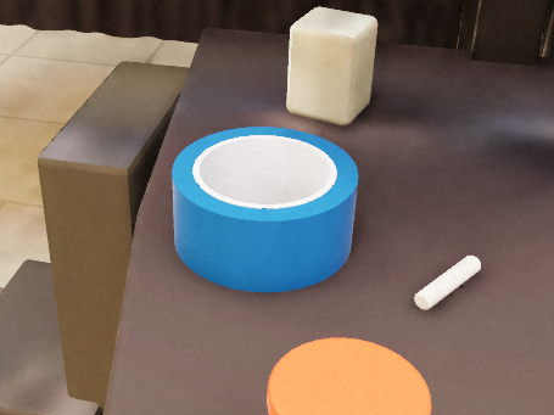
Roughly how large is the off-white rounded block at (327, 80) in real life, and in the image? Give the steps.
True span ≈ 7.8 cm
Edge pixels: (324, 121), (335, 9)
Span in the image = sqrt((335 - 324)^2 + (121 - 9)^2) = 113 px
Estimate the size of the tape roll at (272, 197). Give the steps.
True span ≈ 9.7 cm
Edge pixels: (173, 209), (354, 209)
Span in the image = 354 - 173 = 181 px
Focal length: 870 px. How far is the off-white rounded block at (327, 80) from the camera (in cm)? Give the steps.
Depth = focal length * true span / span in the image = 870 * 7.8 / 113 = 60.1 cm
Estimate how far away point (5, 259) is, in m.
1.452
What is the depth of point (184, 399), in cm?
40.2
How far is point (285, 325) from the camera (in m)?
0.443
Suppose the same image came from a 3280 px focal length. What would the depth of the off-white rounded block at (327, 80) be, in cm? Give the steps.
Depth = focal length * true span / span in the image = 3280 * 7.8 / 113 = 226.4 cm
